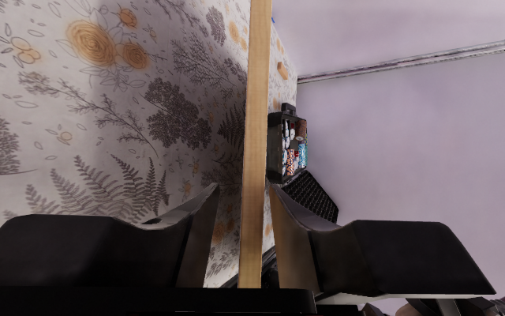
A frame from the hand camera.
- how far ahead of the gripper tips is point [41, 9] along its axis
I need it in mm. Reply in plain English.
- The remaining forward travel before the fingers are even with point [41, 9] is 107mm.
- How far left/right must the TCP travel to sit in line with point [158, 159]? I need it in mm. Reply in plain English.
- Compared with the fingertips, point [158, 159] sits off to the side by 119mm to the left.
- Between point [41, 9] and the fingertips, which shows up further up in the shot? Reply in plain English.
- Point [41, 9] is further up in the shot.
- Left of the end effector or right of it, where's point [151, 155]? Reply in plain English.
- The lateral correction needed for point [151, 155] is to the left.
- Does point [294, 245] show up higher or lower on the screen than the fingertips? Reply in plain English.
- Point [294, 245] is lower in the image.
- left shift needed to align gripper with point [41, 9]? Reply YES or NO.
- YES.
